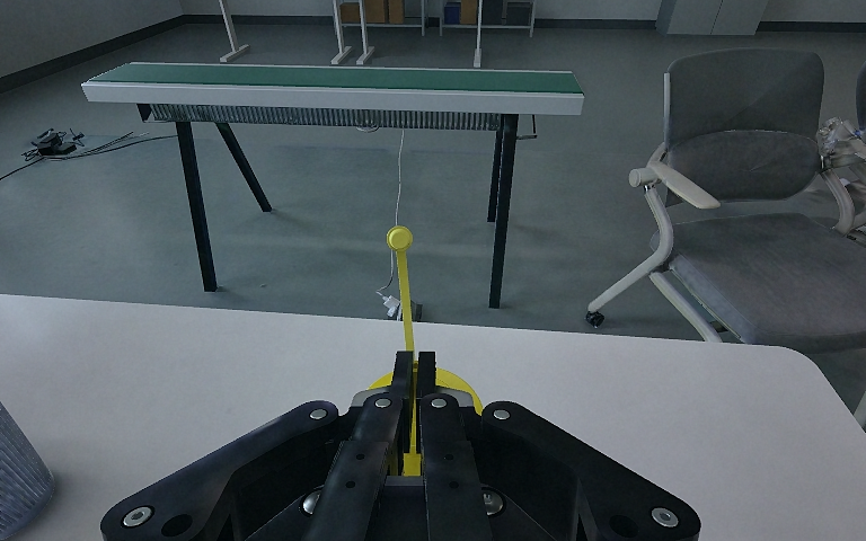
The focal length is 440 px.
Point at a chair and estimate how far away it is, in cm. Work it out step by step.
Location: (753, 294)
Edges: (725, 331), (761, 47)
Apparent size = √((761 − 725)² + (331 − 47)²) = 286 px
Real size ≈ 66.7 cm
Distance = focal length × real size ÷ apparent size = 440 × 66.7 ÷ 286 = 102.6 cm
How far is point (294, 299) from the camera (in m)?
1.613
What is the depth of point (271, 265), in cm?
176.8
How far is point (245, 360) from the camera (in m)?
0.451
